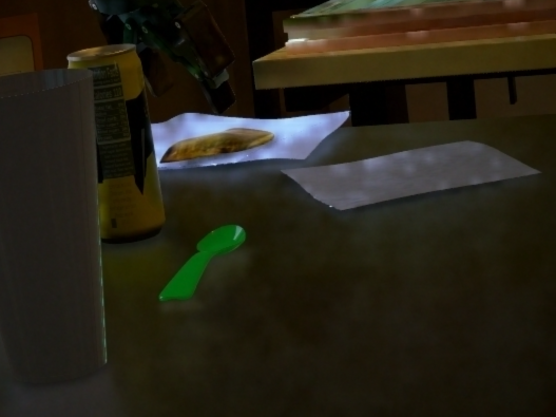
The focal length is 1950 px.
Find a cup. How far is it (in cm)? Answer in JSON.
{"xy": [46, 304], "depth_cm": 113.0}
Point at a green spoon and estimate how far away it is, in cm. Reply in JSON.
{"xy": [175, 288], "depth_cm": 130.1}
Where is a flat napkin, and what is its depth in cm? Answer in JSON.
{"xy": [380, 175], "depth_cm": 155.8}
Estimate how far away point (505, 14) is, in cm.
196.1
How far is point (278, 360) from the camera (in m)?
1.124
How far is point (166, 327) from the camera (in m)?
1.229
